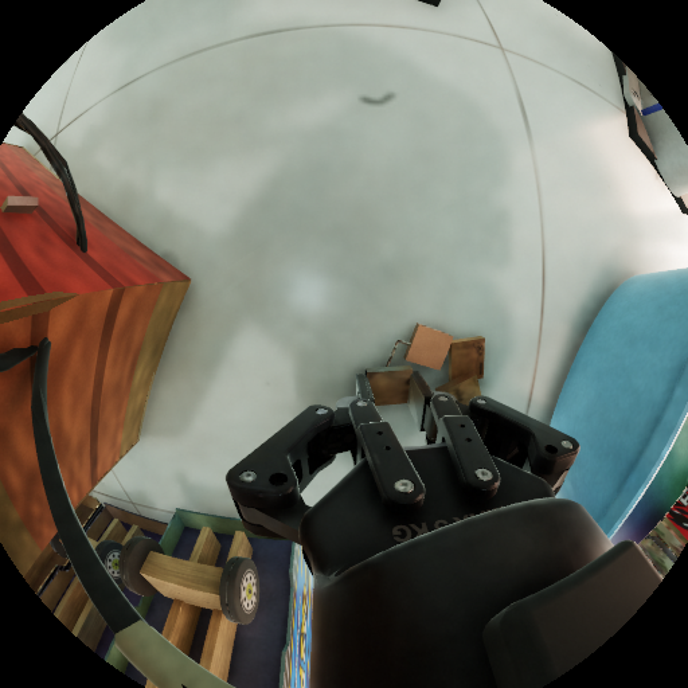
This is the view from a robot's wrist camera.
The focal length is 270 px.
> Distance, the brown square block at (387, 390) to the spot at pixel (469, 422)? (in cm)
7.0
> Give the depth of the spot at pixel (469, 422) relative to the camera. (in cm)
9.5
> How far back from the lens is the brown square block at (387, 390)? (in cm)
16.2
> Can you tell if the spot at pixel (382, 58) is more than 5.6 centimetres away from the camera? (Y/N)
Y
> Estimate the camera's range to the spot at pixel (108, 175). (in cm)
12.1
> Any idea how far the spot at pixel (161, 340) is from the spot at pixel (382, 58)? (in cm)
23.9
